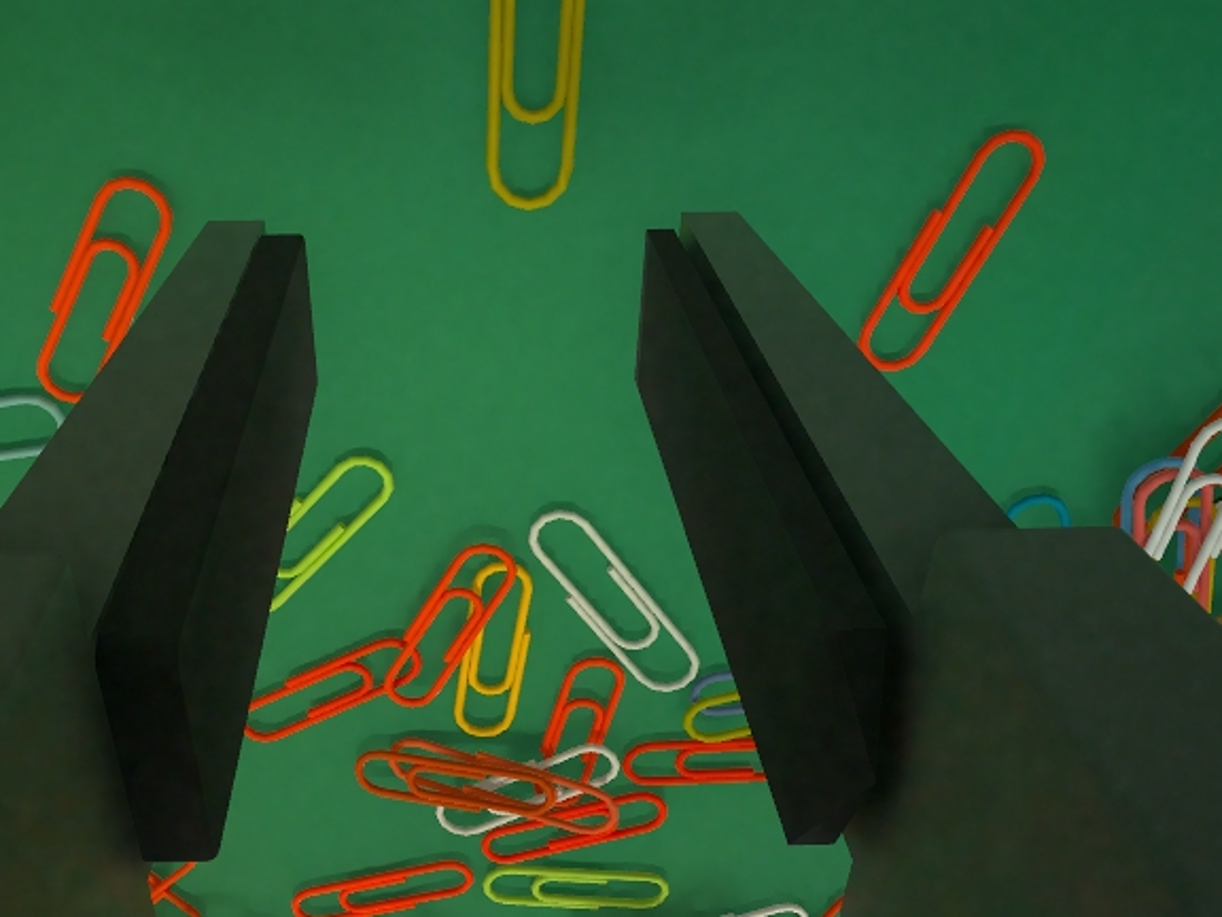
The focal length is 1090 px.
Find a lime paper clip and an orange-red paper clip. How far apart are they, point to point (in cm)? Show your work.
Lime paper clip: pixel (563, 873), depth: about 16.1 cm
Orange-red paper clip: pixel (595, 731), depth: about 14.7 cm
Gap across the image: about 2.5 cm
Depth gap = 16.1 - 14.7 = 1.4 cm
Distance = sqrt(gap across the image^2 + depth gap^2) = sqrt(2.5^2 + 1.4^2) = 2.9 cm
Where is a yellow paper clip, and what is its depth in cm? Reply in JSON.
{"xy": [501, 54], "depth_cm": 10.3}
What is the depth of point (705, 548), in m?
0.062
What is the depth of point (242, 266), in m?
0.071
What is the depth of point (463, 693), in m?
0.143
